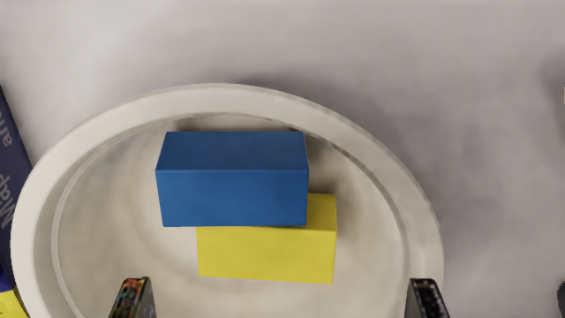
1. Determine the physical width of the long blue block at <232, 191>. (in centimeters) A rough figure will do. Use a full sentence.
Side to side, the width of the long blue block at <232, 191> is about 4 centimeters.
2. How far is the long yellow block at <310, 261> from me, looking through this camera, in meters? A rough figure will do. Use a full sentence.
The camera is separated from the long yellow block at <310, 261> by 0.21 meters.
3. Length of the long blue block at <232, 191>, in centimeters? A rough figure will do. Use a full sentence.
Lengthwise, the long blue block at <232, 191> comes in at around 6 centimeters.
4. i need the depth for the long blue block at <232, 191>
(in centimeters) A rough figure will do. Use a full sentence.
The range from the camera to the long blue block at <232, 191> is 20 centimeters.
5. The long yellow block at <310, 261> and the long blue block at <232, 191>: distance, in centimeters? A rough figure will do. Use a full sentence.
The direct distance between the long yellow block at <310, 261> and the long blue block at <232, 191> works out to 5 centimeters.
